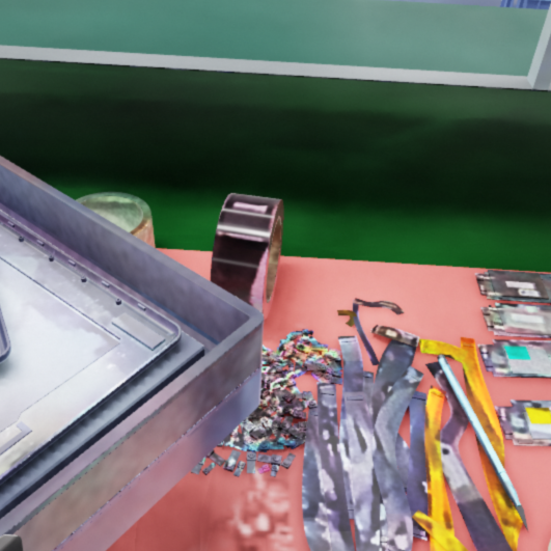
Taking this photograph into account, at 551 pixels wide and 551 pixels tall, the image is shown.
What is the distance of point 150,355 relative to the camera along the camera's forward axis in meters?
0.32

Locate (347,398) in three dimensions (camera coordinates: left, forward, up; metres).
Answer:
(-0.061, 0.525, -0.105)

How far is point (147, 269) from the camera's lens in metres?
0.37

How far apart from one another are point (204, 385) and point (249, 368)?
0.124 ft

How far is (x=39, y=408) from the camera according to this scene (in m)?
0.29

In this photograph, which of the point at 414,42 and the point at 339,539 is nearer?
the point at 339,539

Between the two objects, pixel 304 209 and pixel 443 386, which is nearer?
pixel 443 386

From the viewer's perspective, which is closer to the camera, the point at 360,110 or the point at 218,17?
the point at 360,110

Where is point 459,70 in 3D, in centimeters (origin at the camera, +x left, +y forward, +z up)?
(-32.5, 110.9, 36.3)

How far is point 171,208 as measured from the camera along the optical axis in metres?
0.75

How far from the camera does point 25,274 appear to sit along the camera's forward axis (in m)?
0.37

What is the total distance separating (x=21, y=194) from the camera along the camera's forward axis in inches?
16.94

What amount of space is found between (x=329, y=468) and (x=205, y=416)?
0.19 m

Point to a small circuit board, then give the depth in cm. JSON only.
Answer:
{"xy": [534, 292], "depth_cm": 64.8}

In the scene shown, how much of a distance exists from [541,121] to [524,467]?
2.141 feet

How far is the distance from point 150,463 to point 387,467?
0.784 ft

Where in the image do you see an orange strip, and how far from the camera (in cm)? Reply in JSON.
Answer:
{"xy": [436, 523], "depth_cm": 44.3}

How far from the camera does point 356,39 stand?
47.30 inches

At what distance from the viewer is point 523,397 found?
0.55 m
